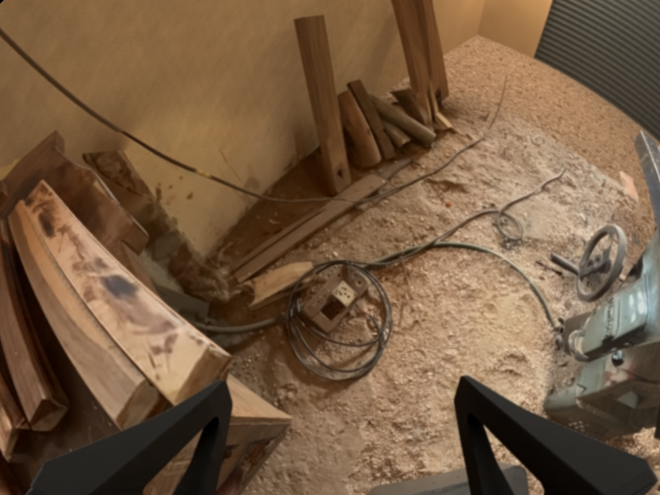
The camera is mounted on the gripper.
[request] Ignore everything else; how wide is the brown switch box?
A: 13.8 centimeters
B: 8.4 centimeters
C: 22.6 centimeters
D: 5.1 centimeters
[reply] A
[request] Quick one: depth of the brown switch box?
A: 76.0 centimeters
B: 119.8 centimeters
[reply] B
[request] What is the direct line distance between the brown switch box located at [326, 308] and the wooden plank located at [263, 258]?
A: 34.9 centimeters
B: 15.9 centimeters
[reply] A
